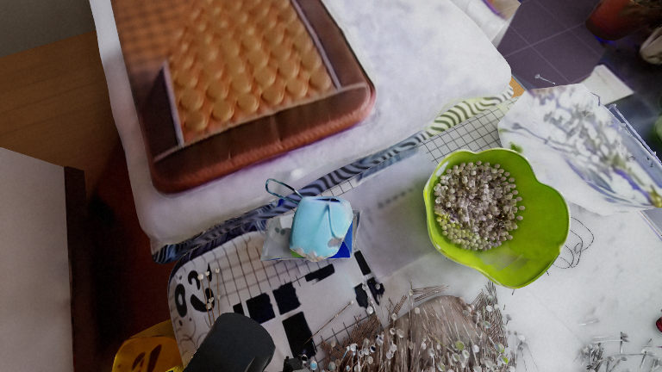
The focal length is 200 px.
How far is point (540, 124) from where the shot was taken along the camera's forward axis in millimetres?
378

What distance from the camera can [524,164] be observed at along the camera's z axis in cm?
36.6

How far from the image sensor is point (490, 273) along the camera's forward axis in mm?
340

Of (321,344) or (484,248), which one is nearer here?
(321,344)

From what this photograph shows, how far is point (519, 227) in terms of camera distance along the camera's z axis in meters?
0.38

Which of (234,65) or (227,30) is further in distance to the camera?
(227,30)

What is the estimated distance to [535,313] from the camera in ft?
1.17

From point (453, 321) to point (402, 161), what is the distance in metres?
0.29

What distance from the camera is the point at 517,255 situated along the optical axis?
13.89 inches

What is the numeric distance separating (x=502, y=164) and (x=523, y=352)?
32.1 cm

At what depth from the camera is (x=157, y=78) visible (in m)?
0.46

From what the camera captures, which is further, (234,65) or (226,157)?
(234,65)

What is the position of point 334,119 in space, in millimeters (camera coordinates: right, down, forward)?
(6, -139, 425)

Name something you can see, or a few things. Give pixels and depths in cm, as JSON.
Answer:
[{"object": "light blue pouch", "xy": [306, 237], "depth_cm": 28.6}, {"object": "green bowl", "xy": [505, 264], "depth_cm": 34.8}, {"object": "white packet", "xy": [553, 121], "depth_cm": 37.9}, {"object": "dried flower stems", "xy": [623, 358], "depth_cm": 31.9}]

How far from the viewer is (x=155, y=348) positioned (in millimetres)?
512

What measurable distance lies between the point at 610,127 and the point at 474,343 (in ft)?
1.51

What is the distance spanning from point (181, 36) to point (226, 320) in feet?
2.12

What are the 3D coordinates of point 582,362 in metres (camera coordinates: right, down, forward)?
(0.411, 0.290, 0.334)
